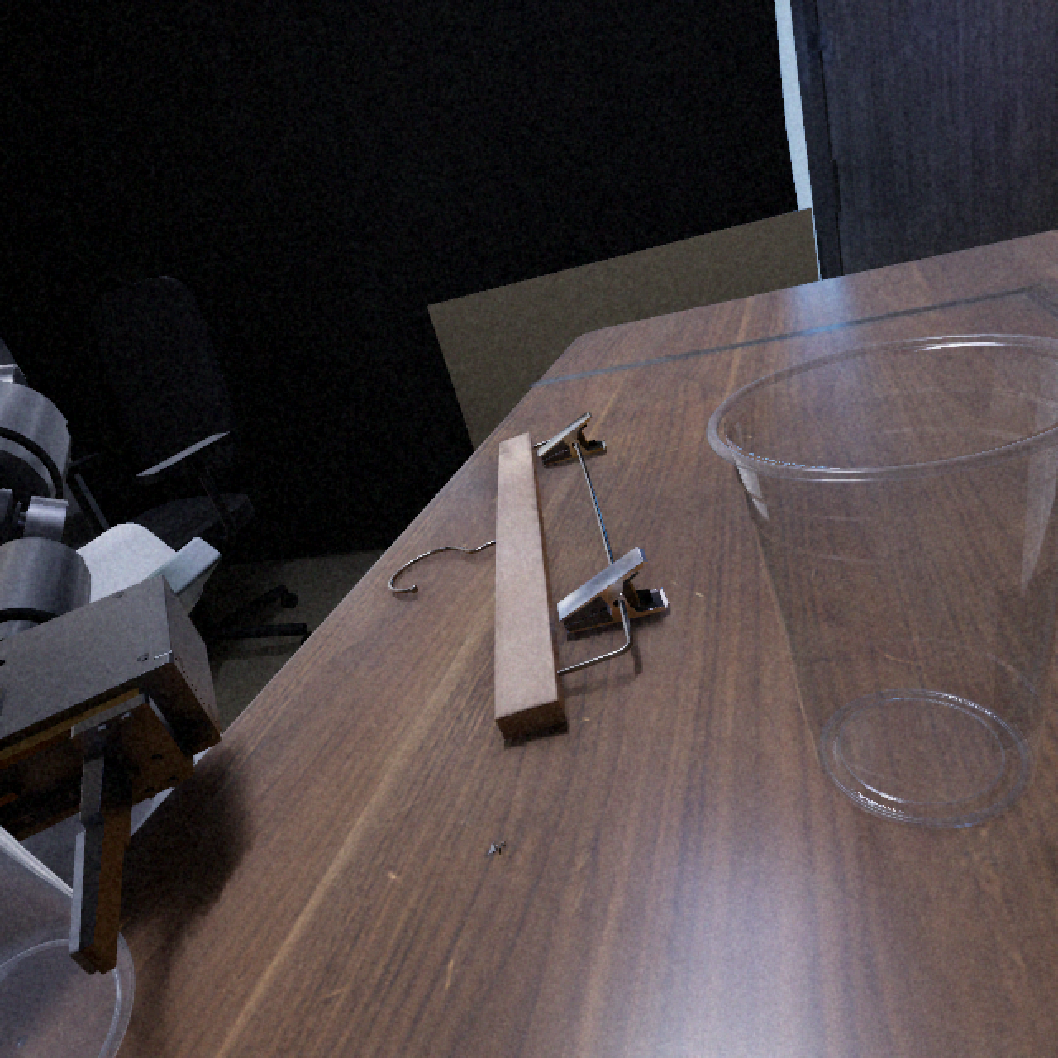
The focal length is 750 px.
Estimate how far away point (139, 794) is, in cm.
26.7
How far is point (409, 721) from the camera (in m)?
0.33
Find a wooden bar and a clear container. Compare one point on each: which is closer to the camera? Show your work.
Wooden bar: pixel (516, 581), depth ≈ 39.5 cm
Clear container: pixel (850, 521), depth ≈ 17.1 cm
Comparison: 17.1 < 39.5
Closer: clear container
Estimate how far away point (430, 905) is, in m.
0.24
